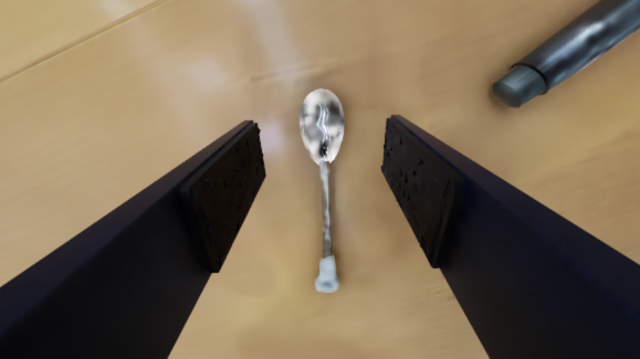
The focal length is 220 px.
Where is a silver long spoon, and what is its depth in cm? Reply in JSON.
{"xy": [317, 114], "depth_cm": 12.3}
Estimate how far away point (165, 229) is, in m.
0.040
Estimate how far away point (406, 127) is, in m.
0.073
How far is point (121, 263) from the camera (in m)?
0.031
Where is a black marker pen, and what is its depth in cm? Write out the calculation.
Position in the image: (549, 54)
Opposite edges: (580, 13), (608, 50)
Size in the image = √((608 - 580)² + (50 - 13)²) = 46 px
Physical size ≈ 2.1 cm
Depth = focal length × physical size / size in the image = 220 × 2.1 / 46 = 10.0 cm
